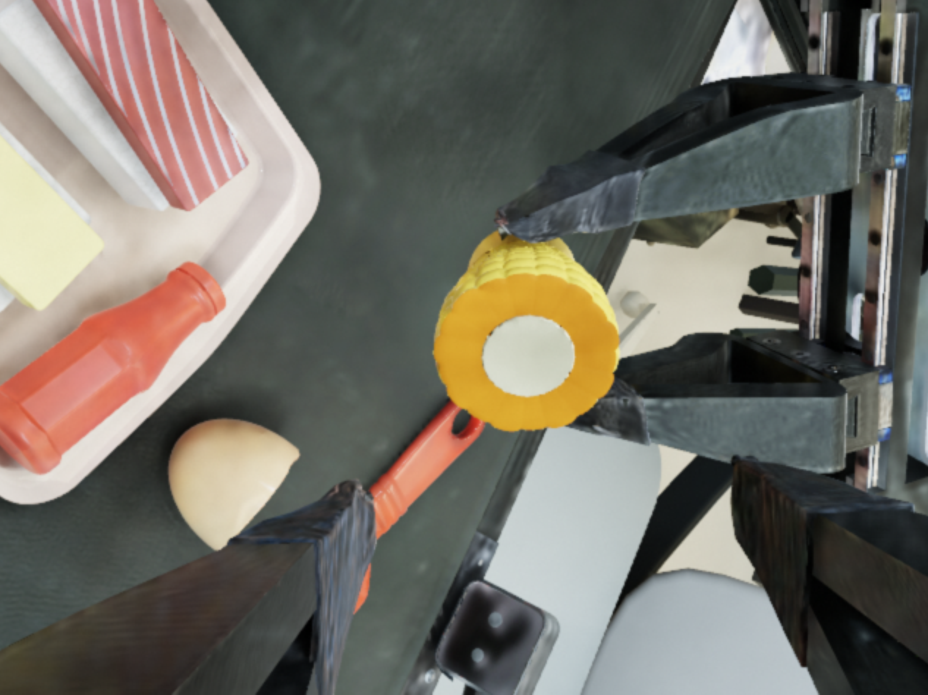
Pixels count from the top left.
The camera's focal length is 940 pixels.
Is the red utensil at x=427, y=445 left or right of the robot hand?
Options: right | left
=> left
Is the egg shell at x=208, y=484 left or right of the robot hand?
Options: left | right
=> left
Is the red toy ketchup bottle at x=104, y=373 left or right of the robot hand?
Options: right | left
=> left
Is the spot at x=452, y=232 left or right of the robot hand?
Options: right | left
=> left
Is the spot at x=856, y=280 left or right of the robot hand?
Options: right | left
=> right
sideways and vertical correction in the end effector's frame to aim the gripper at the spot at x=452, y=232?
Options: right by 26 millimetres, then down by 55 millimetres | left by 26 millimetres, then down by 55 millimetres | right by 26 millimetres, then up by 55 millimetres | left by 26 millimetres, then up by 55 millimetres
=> left by 26 millimetres, then down by 55 millimetres
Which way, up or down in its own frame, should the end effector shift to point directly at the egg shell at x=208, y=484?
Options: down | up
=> down
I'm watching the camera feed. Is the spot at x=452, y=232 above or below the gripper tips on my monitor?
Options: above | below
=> above
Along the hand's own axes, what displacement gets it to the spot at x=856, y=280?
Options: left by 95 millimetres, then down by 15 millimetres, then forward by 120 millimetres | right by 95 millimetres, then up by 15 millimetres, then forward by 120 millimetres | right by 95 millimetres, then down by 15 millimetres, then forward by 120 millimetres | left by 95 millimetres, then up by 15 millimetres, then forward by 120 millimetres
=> right by 95 millimetres, then down by 15 millimetres, then forward by 120 millimetres
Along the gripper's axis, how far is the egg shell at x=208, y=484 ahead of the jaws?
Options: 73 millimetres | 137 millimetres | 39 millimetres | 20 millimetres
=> 137 millimetres
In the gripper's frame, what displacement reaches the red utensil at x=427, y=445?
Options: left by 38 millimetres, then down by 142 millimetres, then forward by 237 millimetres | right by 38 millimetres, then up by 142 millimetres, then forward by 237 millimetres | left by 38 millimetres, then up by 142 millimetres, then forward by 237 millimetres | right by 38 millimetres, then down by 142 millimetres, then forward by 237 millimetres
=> left by 38 millimetres, then down by 142 millimetres, then forward by 237 millimetres
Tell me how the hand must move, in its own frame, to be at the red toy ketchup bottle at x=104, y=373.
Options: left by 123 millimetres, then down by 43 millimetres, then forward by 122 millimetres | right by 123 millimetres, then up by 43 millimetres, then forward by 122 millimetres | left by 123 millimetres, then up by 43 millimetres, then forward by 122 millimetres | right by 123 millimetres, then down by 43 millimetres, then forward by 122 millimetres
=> left by 123 millimetres, then down by 43 millimetres, then forward by 122 millimetres
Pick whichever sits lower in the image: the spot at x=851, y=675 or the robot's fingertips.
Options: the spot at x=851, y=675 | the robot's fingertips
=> the spot at x=851, y=675
